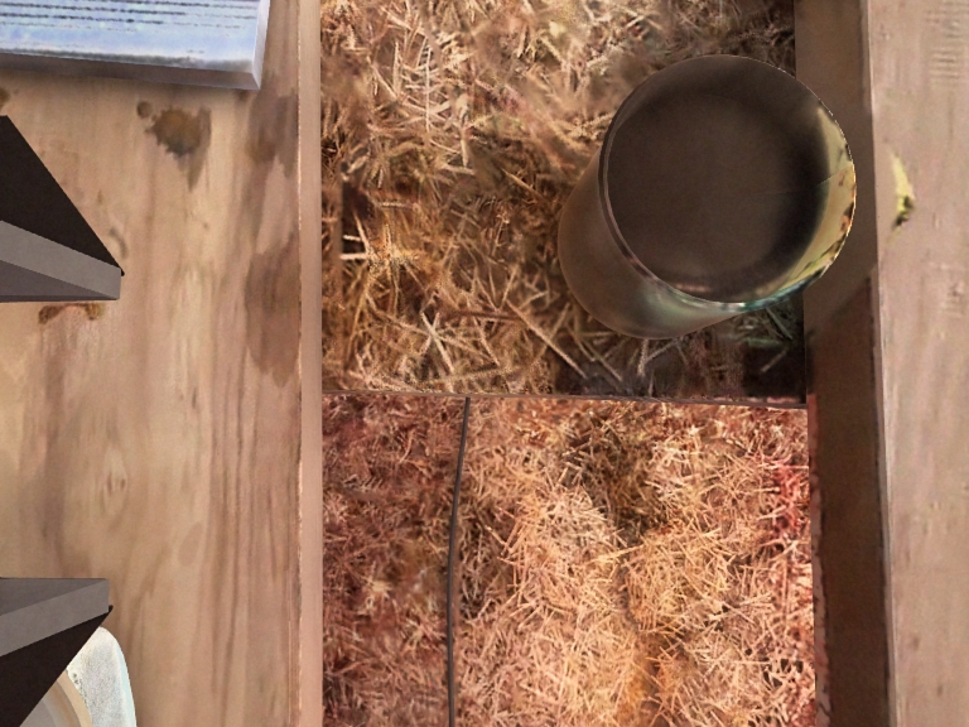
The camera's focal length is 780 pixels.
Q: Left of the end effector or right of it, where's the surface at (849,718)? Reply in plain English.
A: To bring the tool in line with the surface at (849,718), nudge it right.
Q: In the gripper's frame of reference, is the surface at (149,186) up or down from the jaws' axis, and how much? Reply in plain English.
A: In the gripper frame, the vertical correction needed to align with the surface at (149,186) is 9.4 cm up.
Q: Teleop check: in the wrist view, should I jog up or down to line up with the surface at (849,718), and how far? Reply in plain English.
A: Viewed through the wrist-mounted camera, the surface at (849,718) is displaced vertically from the gripper's boresight by 11.5 cm down.
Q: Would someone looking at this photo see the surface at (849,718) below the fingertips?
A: Yes.
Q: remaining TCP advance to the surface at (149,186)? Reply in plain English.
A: Along the gripper's pointing direction, the surface at (149,186) lies ahead of the fingertips by 13.0 cm.
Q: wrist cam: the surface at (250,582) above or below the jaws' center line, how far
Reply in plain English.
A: In the end effector frame, the vertical misalignment between the approach axis and the surface at (250,582) is 5.3 cm down.
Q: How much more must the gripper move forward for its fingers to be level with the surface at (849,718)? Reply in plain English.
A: The approach-axis offset between the TCP and the surface at (849,718) is 19.2 cm.
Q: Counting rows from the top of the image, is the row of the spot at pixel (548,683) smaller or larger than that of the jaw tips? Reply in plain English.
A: The row number is larger for the spot at pixel (548,683).
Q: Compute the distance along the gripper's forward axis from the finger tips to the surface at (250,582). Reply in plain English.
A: The along-axis distance from the fingertips to the surface at (250,582) works out to 13.7 cm.
